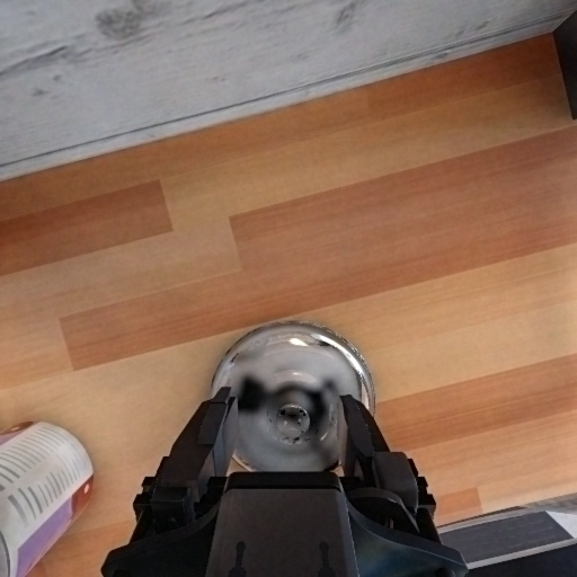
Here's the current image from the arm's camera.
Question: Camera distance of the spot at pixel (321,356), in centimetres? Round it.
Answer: That's 16cm.

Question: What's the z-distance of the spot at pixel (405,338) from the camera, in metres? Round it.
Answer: 0.17m or so.

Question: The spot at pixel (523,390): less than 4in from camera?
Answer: No.

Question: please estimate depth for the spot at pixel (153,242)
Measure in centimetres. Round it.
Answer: Roughly 17cm.

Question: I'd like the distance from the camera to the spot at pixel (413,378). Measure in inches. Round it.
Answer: Close to 7in.

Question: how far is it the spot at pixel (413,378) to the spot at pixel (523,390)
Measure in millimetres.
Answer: approx 61mm

